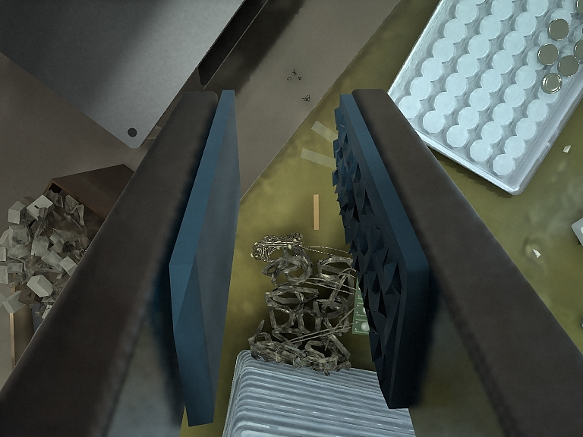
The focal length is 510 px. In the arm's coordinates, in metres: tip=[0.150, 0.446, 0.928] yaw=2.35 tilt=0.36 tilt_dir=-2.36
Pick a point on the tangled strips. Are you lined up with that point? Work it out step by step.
Tangled strips: at (271, 353)
Where the gripper would land: (278, 132)
Error right in the picture ≈ -0.007 m
Error up in the picture ≈ -0.118 m
Picture right, in the arm's axes = (cos(yaw), sin(yaw)) = (cos(2.35), sin(2.35)) = (-0.703, 0.711)
Picture up, in the arm's axes = (-sin(yaw), cos(yaw)) = (-0.711, -0.703)
Move = error right × picture right + error up × picture up = -0.007 × (-0.703, 0.711) + (-0.118) × (-0.711, -0.703) = (0.089, 0.078) m
New position = tip + move = (0.150, 0.446) + (0.089, 0.078) = (0.239, 0.524) m
Distance to move = √(0.089² + 0.078²) = 0.118 m
Lined up (within 0.02 m)? 0.118 ≥ 0.02, so no
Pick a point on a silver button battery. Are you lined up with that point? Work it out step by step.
Silver button battery: at (563, 68)
Where the gripper would land: (278, 132)
Error right in the picture ≈ 0.155 m
Error up in the picture ≈ 0.035 m
Picture right, in the arm's axes = (cos(yaw), sin(yaw)) = (cos(2.35), sin(2.35)) = (-0.703, 0.711)
Picture up, in the arm's axes = (-sin(yaw), cos(yaw)) = (-0.711, -0.703)
Move = error right × picture right + error up × picture up = 0.155 × (-0.703, 0.711) + 0.035 × (-0.711, -0.703) = (-0.134, 0.086) m
New position = tip + move = (0.150, 0.446) + (-0.134, 0.086) = (0.016, 0.532) m
Distance to move = √((-0.134)² + 0.086²) = 0.159 m
Lined up (within 0.02 m)? 0.159 ≥ 0.02, so no
